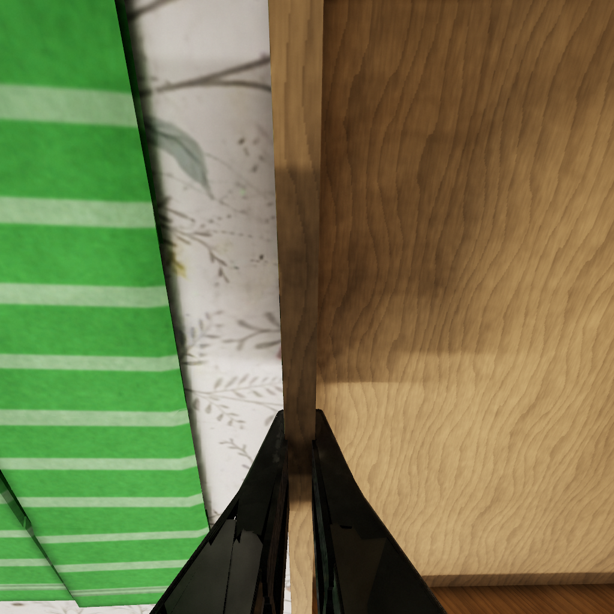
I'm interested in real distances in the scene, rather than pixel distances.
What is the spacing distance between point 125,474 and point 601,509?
231 mm

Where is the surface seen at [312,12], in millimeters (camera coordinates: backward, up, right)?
(-42, 43, 1)

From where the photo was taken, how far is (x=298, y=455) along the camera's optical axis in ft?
0.257

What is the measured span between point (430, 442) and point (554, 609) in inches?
5.82

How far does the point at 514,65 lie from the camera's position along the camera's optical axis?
0.240ft

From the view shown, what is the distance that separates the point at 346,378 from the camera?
111 millimetres

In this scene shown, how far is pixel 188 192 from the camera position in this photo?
0.090 metres

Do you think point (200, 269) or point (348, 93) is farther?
point (200, 269)

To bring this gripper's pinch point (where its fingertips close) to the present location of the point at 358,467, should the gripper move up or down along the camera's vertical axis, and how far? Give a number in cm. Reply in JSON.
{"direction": "down", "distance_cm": 3.5}

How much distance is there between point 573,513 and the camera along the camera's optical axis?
14.7 cm

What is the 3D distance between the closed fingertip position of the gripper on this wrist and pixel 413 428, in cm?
5.5

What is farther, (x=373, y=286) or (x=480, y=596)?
(x=480, y=596)

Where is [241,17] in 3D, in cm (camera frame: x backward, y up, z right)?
(-7.3, 7.3, -1.6)

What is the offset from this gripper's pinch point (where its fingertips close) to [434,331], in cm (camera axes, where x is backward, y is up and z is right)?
(-0.7, 2.9, 4.8)

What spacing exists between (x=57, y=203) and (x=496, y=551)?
0.827 feet

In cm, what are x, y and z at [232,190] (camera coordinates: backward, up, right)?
(-9.0, 3.6, -2.3)

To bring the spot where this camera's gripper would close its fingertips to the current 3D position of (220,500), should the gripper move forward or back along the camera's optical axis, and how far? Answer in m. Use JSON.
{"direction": "forward", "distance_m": 0.054}

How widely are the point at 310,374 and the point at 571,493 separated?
0.540 ft

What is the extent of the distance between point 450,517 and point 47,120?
0.219 meters

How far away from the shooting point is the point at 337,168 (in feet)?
0.269

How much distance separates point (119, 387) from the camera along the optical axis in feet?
0.358

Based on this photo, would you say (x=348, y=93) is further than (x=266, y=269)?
No

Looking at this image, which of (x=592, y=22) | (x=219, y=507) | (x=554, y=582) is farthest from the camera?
(x=554, y=582)

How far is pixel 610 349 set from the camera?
10.8 centimetres

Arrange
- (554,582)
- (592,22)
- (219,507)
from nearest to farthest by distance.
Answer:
(592,22)
(219,507)
(554,582)

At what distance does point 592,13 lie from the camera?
0.069m

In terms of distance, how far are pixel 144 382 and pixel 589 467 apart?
19.8 centimetres
